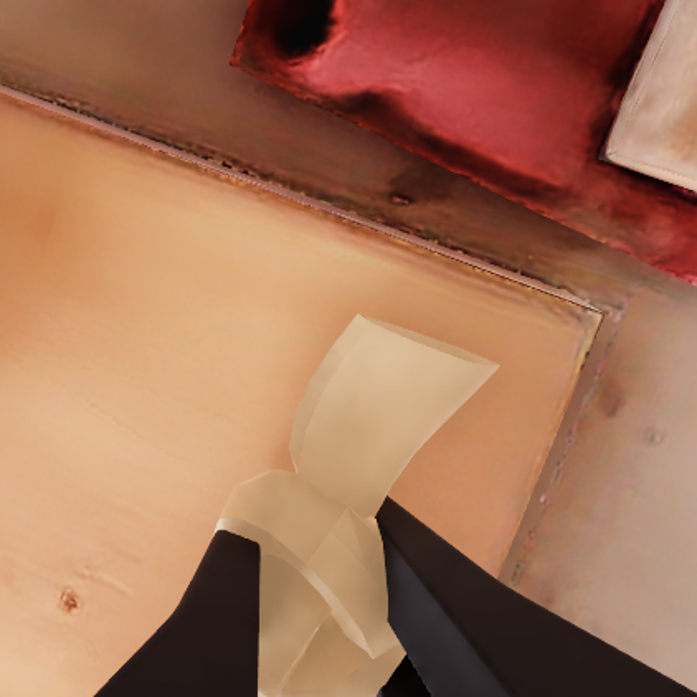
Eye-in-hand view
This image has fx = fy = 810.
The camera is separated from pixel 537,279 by 5.6 inches.
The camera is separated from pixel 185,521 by 5.0 inches.
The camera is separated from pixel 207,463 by 4.9 inches.
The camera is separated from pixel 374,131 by 5.2 inches.
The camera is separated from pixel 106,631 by 5.2 inches.
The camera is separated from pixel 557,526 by 6.0 inches.
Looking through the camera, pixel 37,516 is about 5.0 inches away.
